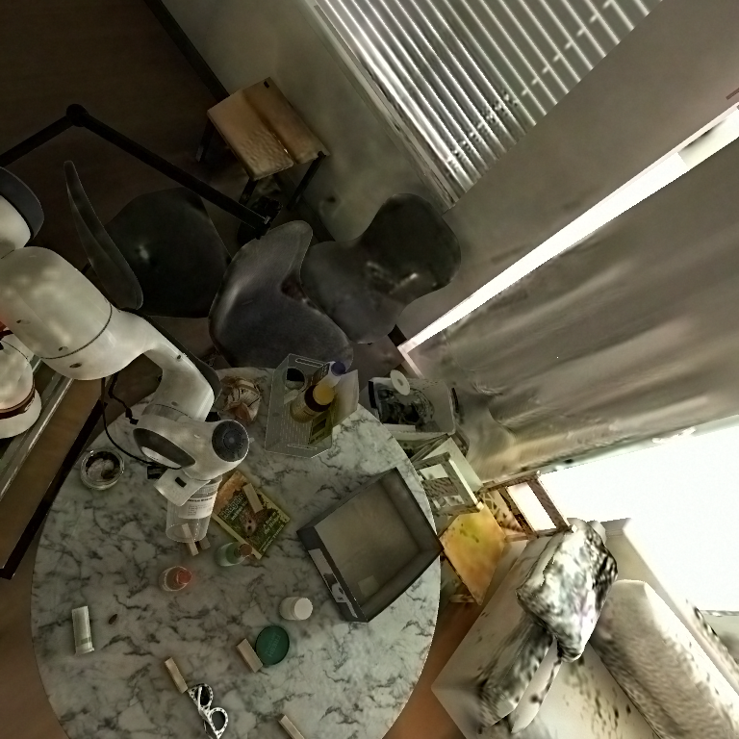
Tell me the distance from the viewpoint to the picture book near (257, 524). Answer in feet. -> Looks like 4.3 feet.
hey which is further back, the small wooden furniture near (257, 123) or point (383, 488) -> The small wooden furniture near (257, 123) sits farther back.
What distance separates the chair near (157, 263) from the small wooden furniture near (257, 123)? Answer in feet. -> Roughly 3.5 feet.
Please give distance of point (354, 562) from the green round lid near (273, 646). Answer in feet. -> 1.0 feet
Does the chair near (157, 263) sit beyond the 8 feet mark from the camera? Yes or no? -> No.
